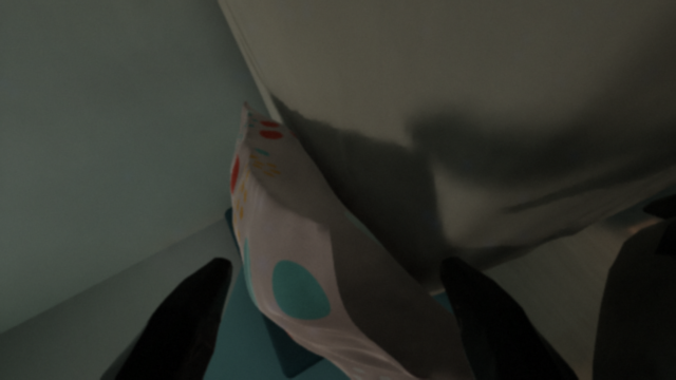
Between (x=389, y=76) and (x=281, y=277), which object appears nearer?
(x=389, y=76)

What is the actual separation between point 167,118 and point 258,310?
0.99 metres

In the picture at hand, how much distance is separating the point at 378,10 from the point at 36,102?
108.8 cm

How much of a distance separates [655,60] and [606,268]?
2.632 ft

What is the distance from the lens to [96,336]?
1.42m

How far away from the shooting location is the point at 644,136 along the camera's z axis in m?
0.08

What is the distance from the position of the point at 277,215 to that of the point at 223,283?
0.06 meters

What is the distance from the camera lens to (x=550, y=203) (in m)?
0.12

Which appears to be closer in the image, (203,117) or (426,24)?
(426,24)

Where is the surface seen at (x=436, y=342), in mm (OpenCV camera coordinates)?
(76, 117, 211)

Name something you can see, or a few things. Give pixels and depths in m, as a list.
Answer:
- pink pillow [390,329]: 0.170 m

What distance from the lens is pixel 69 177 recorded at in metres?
0.97

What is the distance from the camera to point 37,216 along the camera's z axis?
40.74 inches

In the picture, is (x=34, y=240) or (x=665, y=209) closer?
(x=665, y=209)

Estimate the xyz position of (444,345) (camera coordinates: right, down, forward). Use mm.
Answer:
(84, 124, 218)

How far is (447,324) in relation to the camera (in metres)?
0.23

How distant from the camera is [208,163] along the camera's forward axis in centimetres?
124.4

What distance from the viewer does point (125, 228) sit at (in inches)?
51.60
